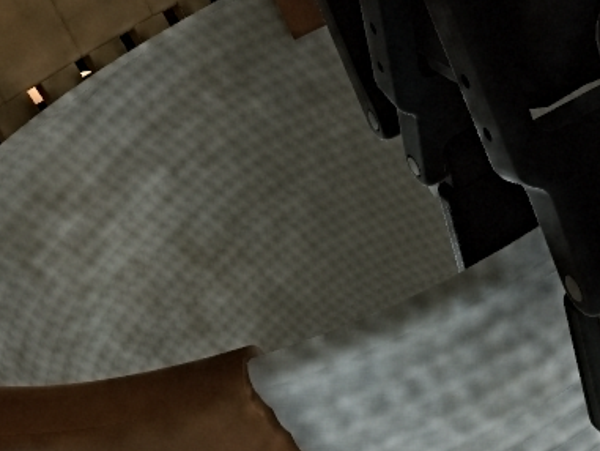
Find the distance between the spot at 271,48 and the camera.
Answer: 53.0cm
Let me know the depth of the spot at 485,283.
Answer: 16.3cm
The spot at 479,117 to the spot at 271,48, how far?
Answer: 42.1cm
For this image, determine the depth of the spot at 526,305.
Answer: 16.9cm
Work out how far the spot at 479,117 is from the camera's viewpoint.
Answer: 12.4cm
